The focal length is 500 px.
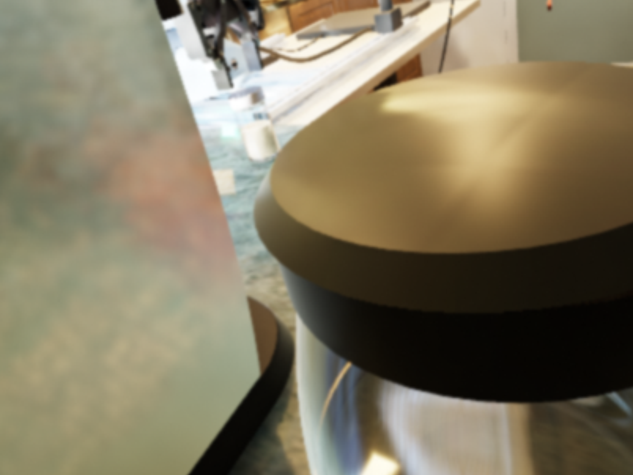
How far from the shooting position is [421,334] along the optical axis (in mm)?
93

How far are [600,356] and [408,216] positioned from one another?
0.043m

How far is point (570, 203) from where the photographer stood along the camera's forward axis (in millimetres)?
90

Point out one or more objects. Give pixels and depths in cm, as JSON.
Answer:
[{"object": "coffee carafe lid", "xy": [433, 235], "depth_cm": 9.3}, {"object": "spice jar", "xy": [268, 143], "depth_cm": 64.3}]

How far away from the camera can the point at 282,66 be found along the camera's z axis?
1319mm

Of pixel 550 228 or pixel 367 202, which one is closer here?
pixel 550 228

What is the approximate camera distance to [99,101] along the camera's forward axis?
0.192m

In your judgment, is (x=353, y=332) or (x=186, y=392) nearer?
(x=353, y=332)

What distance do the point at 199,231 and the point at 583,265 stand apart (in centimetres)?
19.0

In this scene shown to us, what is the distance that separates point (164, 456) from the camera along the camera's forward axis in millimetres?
236

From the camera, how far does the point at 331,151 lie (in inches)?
5.47

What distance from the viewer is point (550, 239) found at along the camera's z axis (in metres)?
0.084

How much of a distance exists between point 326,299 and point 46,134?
128mm

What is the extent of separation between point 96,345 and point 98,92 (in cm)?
9.8

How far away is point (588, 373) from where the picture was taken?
0.089 meters

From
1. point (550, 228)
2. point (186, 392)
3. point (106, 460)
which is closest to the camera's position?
point (550, 228)

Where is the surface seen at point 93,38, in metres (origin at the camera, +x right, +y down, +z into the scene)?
(-0.083, -0.075, 0.188)

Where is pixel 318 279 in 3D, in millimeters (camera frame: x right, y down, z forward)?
(1, 9, 103)
